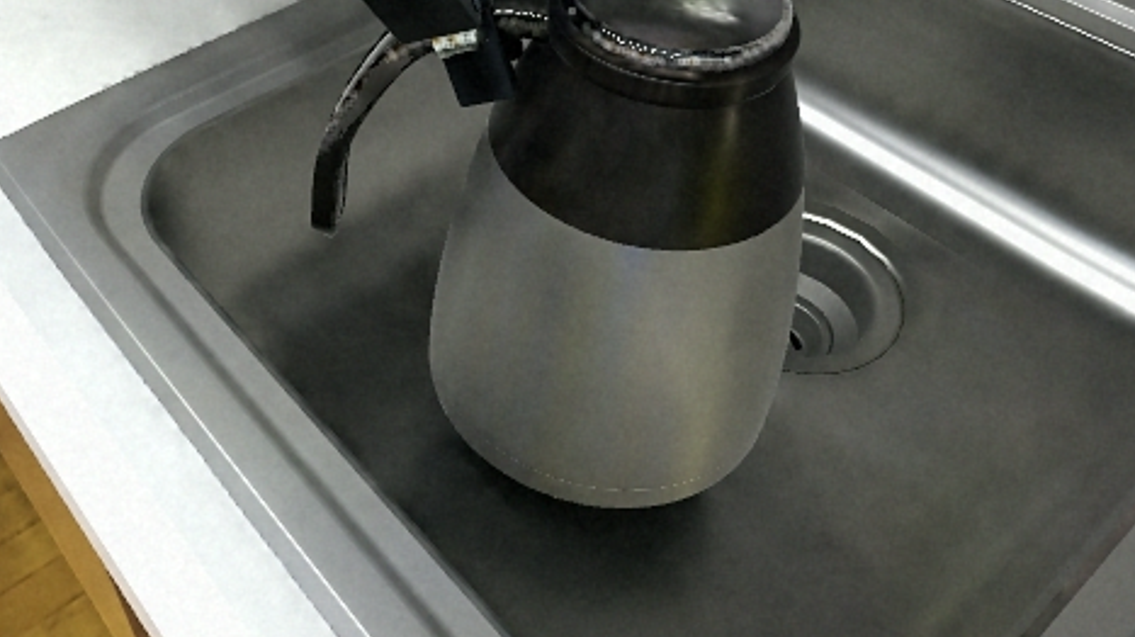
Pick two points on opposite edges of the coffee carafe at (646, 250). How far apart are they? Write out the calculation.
Real span ≈ 13.0 cm
Edges: (452, 217), (799, 276)
Span in pixels = sqrt((799 - 452)^2 + (276 - 217)^2) = 352 px
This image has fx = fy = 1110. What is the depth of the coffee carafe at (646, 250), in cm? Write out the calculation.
Depth = focal length * real span / span in pixels = 1110 * 13.0 / 352 = 41.0 cm
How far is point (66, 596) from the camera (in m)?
1.242
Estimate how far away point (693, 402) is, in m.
0.407
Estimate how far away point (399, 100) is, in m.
0.575
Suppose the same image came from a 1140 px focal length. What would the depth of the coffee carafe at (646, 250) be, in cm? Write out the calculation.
Depth = focal length * real span / span in pixels = 1140 * 13.0 / 352 = 42.1 cm
